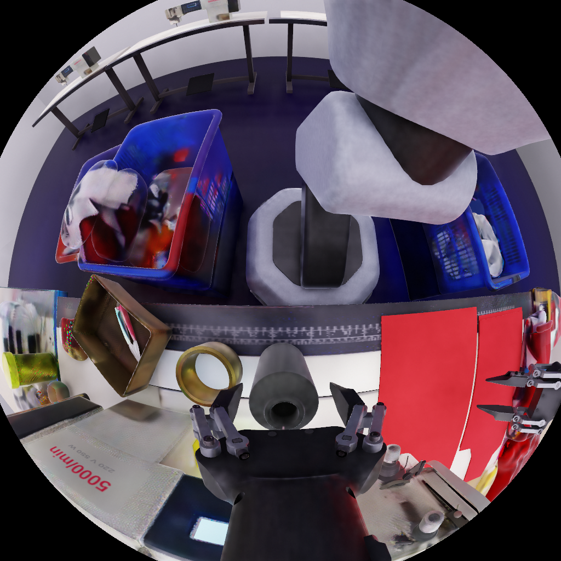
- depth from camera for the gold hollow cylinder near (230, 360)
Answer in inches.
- ~9.0 inches
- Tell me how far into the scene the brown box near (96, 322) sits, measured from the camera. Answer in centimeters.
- ~25.7 centimeters
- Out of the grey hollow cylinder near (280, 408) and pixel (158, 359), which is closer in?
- the grey hollow cylinder near (280, 408)
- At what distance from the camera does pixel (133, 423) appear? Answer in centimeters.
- ~18.3 centimeters
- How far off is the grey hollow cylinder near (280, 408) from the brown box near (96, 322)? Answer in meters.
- ~0.337 meters
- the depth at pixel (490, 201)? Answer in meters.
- ~0.570 meters
